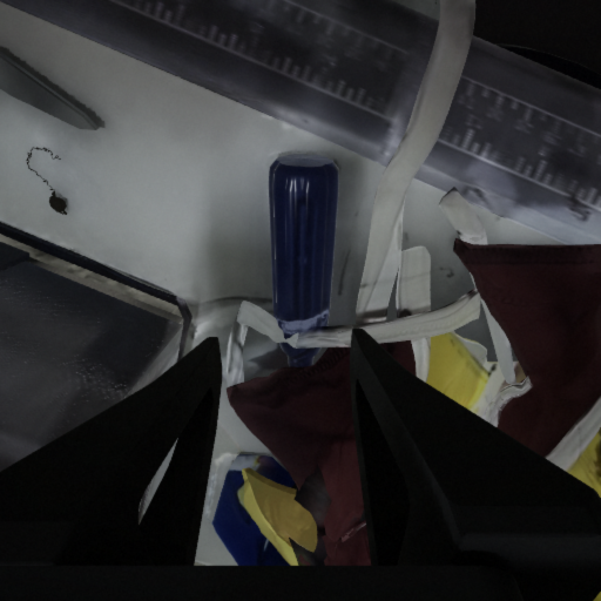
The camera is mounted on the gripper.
Can you measure the spot at pixel (424, 372) to the blue handled screwdriver at (297, 209)? Reply in plain English.
The actual distance between the spot at pixel (424, 372) and the blue handled screwdriver at (297, 209) is close to 7.5 cm.
Work out how far the blue handled screwdriver at (297, 209) is from the camera's viewpoint. Reply in plain English.
Judging by eye, the blue handled screwdriver at (297, 209) is 14.0 cm from the camera.
Let me know the depth of the spot at pixel (283, 598). Reply in plain English.
In this image, the depth of the spot at pixel (283, 598) is roughly 4.7 cm.
does the camera sit more than 8 cm from the spot at pixel (384, 304)
Yes
